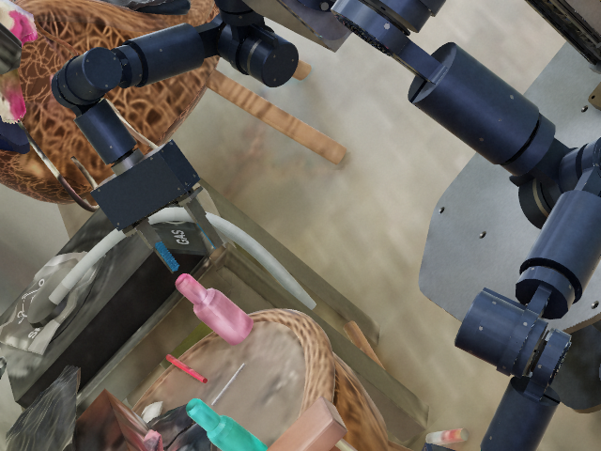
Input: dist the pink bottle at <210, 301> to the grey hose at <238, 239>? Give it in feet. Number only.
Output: 0.9
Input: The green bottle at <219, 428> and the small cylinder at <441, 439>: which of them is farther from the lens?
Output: small cylinder
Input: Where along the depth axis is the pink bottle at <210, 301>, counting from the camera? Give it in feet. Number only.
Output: 10.8
